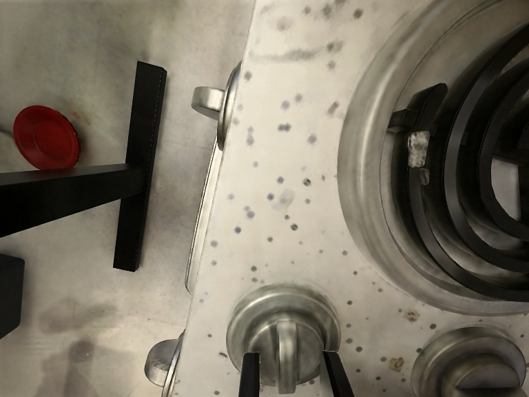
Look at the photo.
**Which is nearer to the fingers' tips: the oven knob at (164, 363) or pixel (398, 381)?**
pixel (398, 381)

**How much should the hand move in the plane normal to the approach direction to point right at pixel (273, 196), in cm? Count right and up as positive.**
[-0.6, 7.0]

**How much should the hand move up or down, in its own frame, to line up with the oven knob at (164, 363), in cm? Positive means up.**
-6.0

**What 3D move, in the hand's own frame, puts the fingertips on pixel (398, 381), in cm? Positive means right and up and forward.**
[5.8, -2.7, 1.8]

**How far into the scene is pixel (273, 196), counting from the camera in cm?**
9.2

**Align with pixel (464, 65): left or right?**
right

